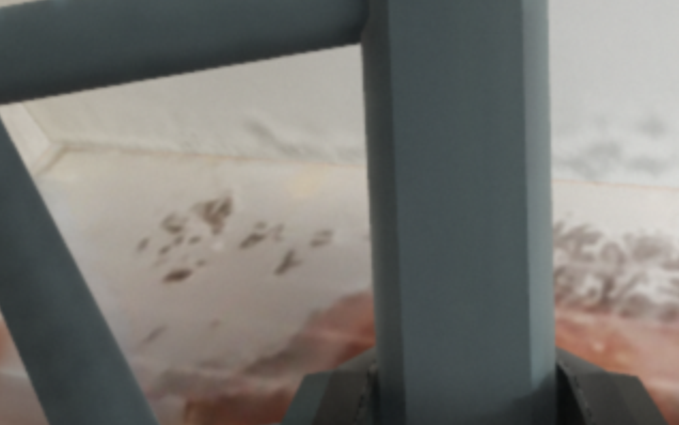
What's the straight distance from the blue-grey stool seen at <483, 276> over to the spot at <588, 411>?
26 millimeters.
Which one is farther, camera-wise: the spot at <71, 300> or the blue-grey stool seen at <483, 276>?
The spot at <71, 300>.
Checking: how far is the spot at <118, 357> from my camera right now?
417 millimeters.
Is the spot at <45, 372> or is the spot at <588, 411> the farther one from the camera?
The spot at <45, 372>.
